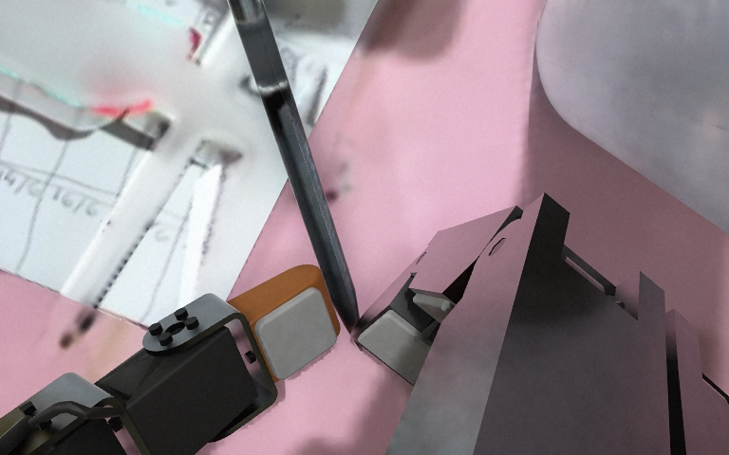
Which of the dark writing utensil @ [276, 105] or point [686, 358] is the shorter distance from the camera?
point [686, 358]
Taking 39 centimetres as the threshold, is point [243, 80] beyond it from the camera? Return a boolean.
false
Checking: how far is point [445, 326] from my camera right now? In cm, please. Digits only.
11.1
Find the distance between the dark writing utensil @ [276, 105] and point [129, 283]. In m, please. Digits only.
0.085
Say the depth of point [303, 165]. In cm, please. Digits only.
19.4
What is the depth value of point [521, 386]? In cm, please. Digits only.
8.0
